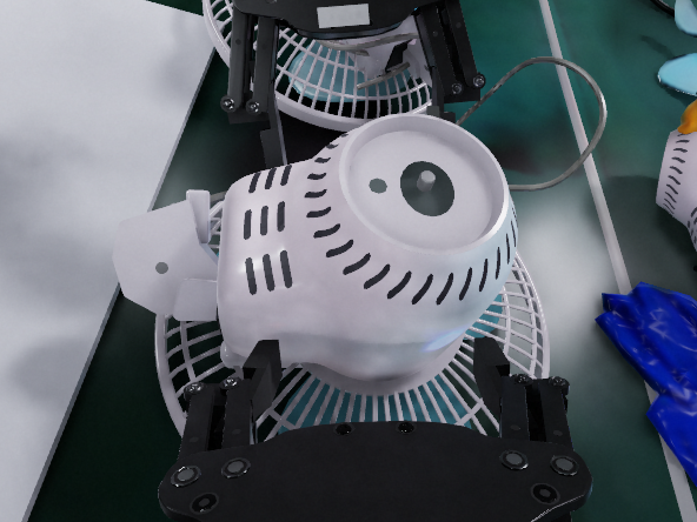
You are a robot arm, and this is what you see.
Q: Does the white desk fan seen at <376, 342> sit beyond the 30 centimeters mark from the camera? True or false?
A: false
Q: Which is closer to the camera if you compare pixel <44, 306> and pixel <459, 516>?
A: pixel <459, 516>
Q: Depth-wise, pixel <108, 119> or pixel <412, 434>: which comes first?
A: pixel <412, 434>
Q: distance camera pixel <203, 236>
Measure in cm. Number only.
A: 20.4
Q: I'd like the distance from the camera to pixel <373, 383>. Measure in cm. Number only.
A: 21.2
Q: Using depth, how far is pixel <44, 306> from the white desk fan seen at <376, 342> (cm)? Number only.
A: 18.9
